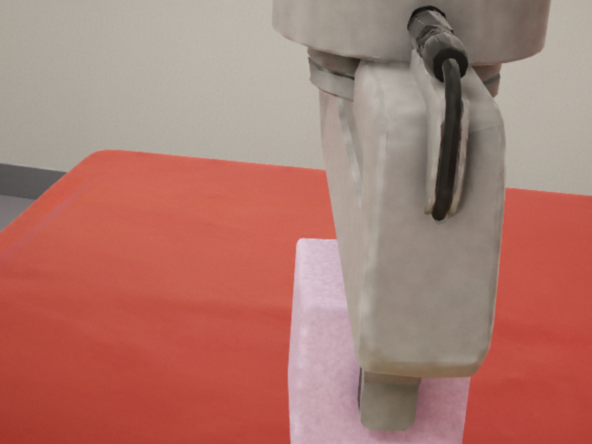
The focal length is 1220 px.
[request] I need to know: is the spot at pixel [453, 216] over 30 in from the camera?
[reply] No.
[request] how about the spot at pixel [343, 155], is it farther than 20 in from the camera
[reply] No.
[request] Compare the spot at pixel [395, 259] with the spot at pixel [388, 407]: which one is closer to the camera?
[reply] The spot at pixel [395, 259].
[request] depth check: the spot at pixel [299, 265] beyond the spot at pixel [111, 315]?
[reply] No.
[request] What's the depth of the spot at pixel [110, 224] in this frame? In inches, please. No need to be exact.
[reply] 30 in.
